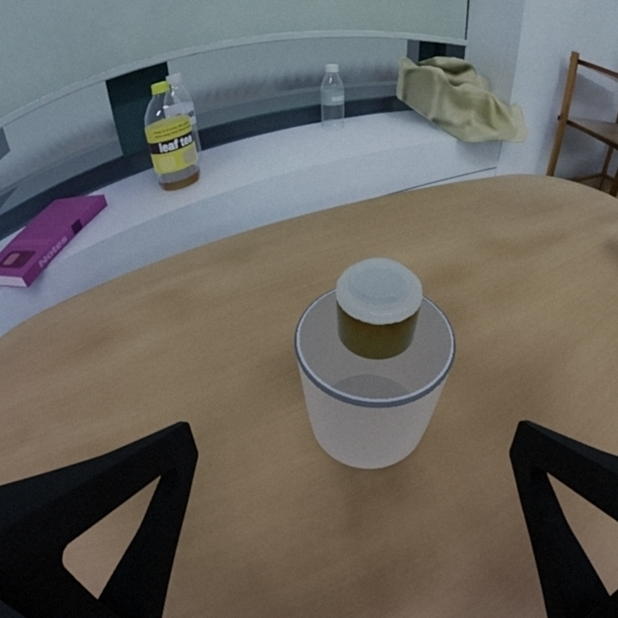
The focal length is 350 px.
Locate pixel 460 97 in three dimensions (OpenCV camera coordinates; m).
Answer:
(0.364, -0.538, 0.712)

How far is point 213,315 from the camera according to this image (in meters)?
0.27

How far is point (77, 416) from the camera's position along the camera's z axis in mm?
208

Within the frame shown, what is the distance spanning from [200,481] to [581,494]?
0.18m

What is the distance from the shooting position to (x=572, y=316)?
234 mm

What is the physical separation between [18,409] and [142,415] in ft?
0.43

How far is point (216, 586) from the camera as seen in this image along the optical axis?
13.2cm

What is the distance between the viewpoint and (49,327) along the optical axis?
0.913ft

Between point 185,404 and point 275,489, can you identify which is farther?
point 185,404

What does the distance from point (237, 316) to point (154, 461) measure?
0.631 ft

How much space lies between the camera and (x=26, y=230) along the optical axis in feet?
1.75

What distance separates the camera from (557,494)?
0.463ft

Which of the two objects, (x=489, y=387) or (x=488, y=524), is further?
(x=489, y=387)

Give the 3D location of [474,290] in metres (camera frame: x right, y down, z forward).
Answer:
(0.135, -0.016, 0.266)

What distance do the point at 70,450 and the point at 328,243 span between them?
0.908ft

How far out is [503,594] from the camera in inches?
4.36

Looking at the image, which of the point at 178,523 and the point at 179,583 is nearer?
the point at 178,523
